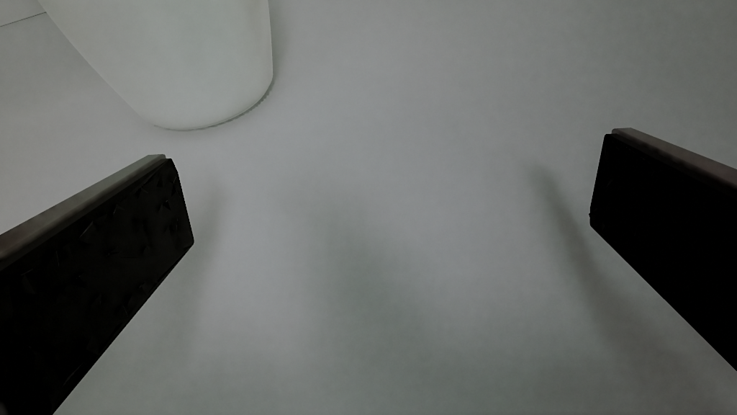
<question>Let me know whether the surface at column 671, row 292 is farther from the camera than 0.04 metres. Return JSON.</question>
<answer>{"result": true}</answer>
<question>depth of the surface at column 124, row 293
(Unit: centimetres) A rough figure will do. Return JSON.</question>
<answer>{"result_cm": 8}</answer>
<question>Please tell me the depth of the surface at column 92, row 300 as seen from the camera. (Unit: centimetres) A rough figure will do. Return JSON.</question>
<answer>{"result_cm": 7}</answer>
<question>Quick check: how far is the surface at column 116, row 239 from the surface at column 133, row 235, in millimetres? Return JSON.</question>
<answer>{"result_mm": 5}</answer>
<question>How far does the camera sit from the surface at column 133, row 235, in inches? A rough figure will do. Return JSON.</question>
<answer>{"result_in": 3}</answer>
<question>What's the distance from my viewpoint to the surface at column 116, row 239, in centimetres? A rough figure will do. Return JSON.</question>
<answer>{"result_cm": 7}</answer>
